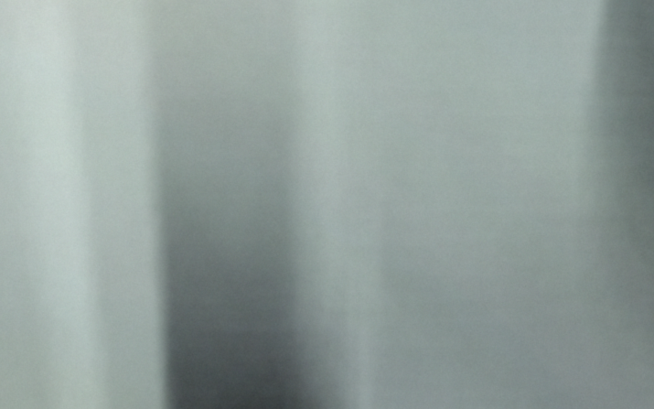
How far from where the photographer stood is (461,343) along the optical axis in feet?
0.432

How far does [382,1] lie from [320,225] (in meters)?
0.032

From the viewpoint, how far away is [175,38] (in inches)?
4.24

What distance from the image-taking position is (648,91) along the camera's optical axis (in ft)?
0.376

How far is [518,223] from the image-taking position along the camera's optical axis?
123mm

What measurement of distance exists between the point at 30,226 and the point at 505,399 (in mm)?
76

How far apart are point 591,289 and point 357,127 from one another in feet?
0.143

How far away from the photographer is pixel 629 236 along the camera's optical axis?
4.91 inches

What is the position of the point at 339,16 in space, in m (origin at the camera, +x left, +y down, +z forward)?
(-0.002, -0.023, 0.108)

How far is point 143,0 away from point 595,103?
0.060m

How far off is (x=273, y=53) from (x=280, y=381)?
5.2 centimetres

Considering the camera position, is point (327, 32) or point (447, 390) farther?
point (447, 390)

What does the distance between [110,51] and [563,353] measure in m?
0.080

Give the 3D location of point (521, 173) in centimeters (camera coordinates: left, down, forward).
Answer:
(-2.7, -0.4, 11.9)

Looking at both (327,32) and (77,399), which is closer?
(327,32)

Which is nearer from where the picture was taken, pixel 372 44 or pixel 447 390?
pixel 372 44

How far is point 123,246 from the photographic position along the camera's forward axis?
0.121 metres

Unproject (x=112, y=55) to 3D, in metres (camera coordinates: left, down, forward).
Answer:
(0.027, -0.019, 0.108)

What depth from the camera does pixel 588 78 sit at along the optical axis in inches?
4.46

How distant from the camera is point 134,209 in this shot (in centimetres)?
11.8

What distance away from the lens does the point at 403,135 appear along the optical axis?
0.116 metres
